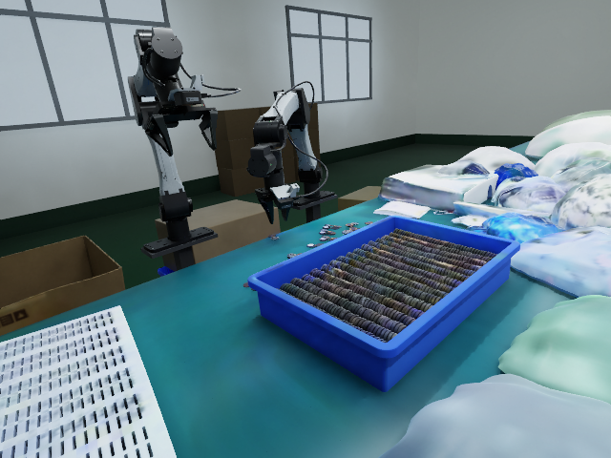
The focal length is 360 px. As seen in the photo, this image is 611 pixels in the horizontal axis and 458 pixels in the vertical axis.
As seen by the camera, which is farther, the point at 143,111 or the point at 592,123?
the point at 592,123

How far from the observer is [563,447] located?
12.76 inches

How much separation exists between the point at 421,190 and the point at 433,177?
0.388 feet

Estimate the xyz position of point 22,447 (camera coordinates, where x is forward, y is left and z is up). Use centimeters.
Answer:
(41.2, 32.1, -24.8)

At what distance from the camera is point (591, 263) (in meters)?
0.666

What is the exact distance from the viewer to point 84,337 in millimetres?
608

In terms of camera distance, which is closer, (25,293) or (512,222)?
(512,222)

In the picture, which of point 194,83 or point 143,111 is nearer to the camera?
point 194,83

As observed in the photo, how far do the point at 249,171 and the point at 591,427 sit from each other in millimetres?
805

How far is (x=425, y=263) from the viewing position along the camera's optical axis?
0.731m

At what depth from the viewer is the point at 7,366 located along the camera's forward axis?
0.547m

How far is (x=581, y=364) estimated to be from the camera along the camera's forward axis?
459mm

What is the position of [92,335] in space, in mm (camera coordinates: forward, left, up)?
(612, 359, -179)

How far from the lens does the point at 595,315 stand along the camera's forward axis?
21.46 inches

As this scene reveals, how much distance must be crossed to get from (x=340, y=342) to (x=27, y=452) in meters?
0.392

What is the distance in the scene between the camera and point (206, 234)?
1.123m

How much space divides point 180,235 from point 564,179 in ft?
3.773
